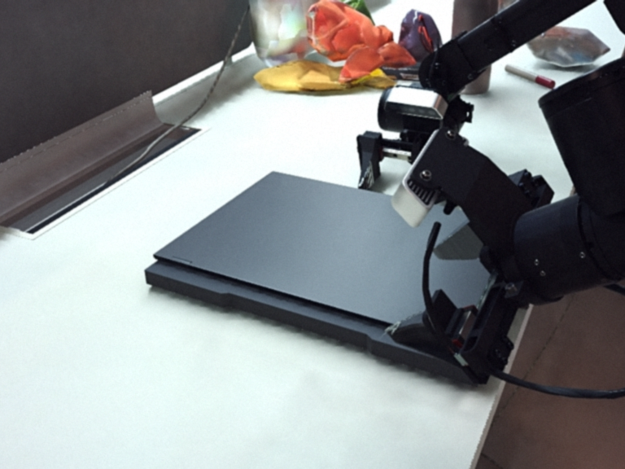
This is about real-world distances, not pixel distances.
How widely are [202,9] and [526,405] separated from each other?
110.4 cm

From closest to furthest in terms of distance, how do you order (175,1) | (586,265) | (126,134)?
(586,265) < (126,134) < (175,1)

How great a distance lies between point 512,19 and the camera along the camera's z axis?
873mm

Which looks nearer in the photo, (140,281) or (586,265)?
(586,265)

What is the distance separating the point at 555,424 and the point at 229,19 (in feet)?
3.619

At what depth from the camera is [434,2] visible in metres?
1.899

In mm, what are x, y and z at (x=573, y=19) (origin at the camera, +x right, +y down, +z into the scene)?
(613, -504, 1695)

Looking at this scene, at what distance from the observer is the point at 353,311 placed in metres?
0.652

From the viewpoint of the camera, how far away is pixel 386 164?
1.005 metres

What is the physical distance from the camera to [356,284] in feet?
2.269

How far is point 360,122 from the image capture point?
1.147 m

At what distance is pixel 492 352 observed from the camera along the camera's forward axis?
43.4 centimetres

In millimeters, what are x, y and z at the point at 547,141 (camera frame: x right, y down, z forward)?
(346, -137, 1063)

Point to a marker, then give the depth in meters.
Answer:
[548,85], 1.258 meters

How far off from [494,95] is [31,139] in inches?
29.69

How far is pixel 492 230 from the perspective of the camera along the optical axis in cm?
43.7

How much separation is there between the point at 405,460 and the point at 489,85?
86.8 cm

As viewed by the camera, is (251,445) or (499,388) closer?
(251,445)
